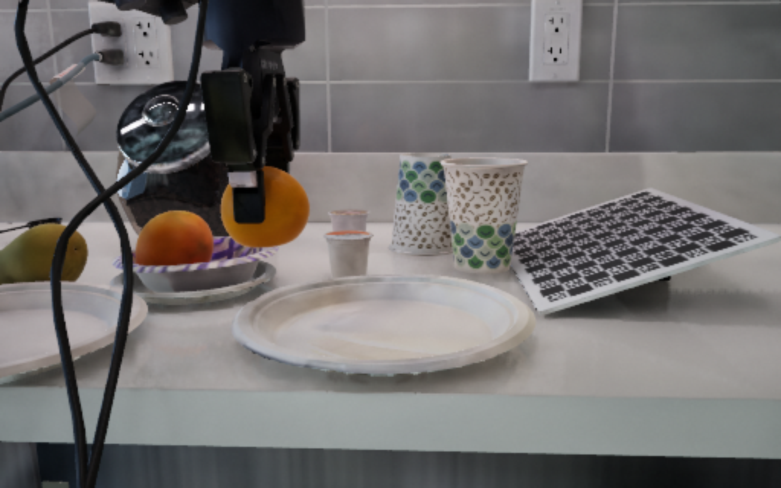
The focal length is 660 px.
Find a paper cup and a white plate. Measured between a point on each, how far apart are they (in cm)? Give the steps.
Paper cup: pixel (485, 243), depth ≈ 66.8 cm
White plate: pixel (401, 342), depth ≈ 48.4 cm
Gap across the image ≈ 11.4 cm
Depth gap = 66.8 − 48.4 = 18.4 cm
Distance = √(gap across the image² + depth gap²) = √(11.4² + 18.4²) = 21.6 cm
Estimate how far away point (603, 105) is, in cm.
94.0
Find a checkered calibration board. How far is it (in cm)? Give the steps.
Position in the image: (615, 247)
Edge pixels: (518, 278), (723, 213)
Apparent span = √((723 − 518)² + (278 − 213)²) = 215 px
Real span ≈ 19.9 cm
Depth = focal length × real span ÷ apparent span = 660 × 19.9 ÷ 215 = 61.1 cm
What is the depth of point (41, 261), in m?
0.59
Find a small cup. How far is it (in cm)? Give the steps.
Position in the image: (353, 253)
Edge pixels: (328, 253), (368, 253)
Apparent span = 368 − 328 = 40 px
Real span ≈ 4.0 cm
Depth = focal length × real span ÷ apparent span = 660 × 4.0 ÷ 40 = 66.0 cm
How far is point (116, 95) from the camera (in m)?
0.98
